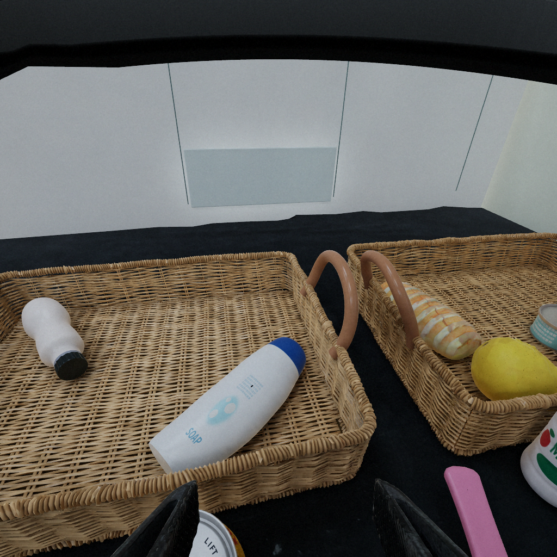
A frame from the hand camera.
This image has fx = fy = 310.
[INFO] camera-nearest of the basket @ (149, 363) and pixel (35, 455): Pixel (35, 455)
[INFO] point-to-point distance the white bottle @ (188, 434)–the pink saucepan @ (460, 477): 7.4 in
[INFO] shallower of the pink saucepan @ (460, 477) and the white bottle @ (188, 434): The pink saucepan
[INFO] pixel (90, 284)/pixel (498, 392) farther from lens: Pixel (90, 284)
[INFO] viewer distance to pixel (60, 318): 13.9 in
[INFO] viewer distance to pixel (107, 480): 9.7 in
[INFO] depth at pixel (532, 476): 9.7 in
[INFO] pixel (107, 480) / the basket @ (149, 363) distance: 4.7 in
